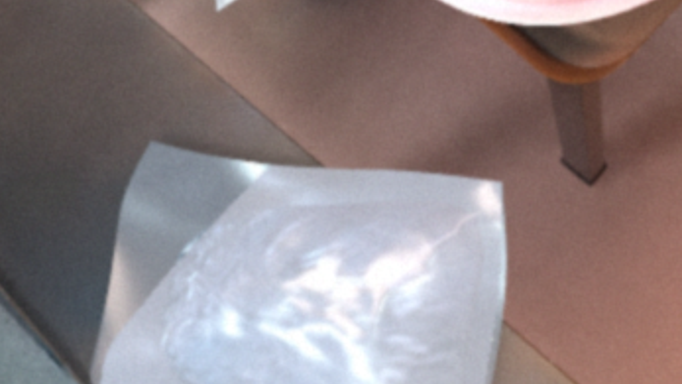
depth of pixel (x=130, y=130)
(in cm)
Roughly 69.8 cm.
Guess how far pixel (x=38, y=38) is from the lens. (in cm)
Roughly 71.5 cm.
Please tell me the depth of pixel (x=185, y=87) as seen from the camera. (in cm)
Roughly 69.6 cm.
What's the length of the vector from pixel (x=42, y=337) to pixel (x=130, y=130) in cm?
Roughly 10.9 cm.
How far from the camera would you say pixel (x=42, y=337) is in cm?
Roughly 68.1 cm.
